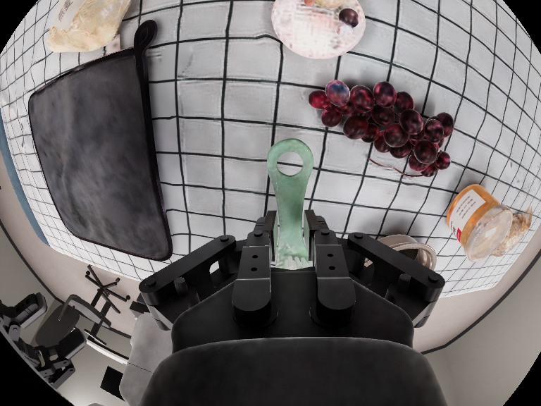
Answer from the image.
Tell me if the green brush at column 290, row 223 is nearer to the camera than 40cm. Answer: Yes
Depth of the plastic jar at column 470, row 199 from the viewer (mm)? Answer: Depth: 180mm.
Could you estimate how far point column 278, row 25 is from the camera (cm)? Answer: Somewhere near 10.8cm.
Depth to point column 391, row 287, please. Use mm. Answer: Estimated at 76mm.
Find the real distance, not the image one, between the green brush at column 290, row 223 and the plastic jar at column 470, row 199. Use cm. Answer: I'd say 23.2cm.
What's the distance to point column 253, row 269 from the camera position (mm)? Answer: I'd estimate 80mm.
